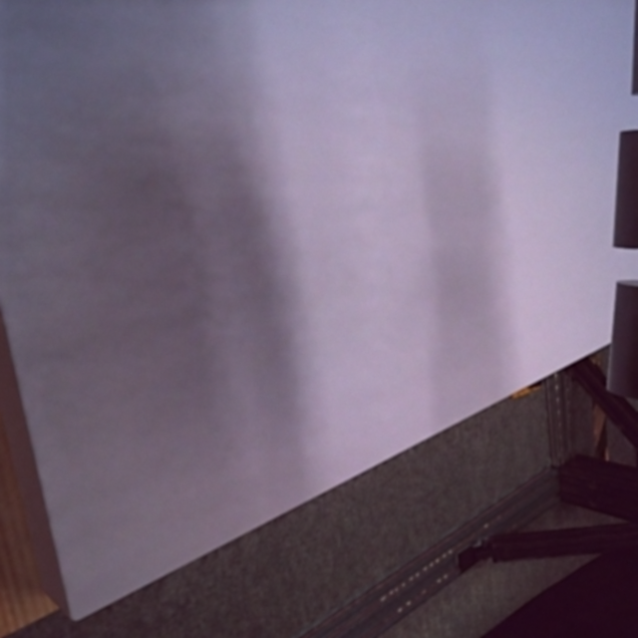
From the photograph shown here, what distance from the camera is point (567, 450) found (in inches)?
59.62

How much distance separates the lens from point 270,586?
3.407ft

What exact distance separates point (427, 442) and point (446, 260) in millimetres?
1035

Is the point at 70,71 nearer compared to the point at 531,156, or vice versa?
the point at 70,71

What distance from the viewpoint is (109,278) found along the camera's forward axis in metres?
0.168

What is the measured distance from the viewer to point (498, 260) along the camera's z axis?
26.6 centimetres

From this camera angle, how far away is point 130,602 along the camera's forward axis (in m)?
0.893

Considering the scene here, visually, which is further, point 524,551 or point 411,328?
point 524,551

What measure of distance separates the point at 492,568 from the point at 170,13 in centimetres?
140.5

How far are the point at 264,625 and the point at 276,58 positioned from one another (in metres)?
0.991

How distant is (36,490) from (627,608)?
1.594 meters

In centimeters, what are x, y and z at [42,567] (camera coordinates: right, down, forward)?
(-6.8, 6.1, 17.6)

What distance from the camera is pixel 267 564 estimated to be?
1032 millimetres

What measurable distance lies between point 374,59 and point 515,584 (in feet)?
4.731

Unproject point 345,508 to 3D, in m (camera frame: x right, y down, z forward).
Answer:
(0.042, 0.300, 1.126)

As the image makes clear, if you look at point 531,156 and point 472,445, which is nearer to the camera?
point 531,156

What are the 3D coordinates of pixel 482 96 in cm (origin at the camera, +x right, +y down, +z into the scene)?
(5.8, -7.9, 25.3)

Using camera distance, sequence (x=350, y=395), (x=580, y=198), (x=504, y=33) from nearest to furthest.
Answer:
(x=350, y=395) < (x=504, y=33) < (x=580, y=198)

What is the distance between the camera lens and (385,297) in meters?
0.228

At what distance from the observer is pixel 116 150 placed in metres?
0.166

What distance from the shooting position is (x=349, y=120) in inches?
8.37

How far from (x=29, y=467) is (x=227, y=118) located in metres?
0.099

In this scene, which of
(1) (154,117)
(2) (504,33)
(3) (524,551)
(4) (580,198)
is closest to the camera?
(1) (154,117)
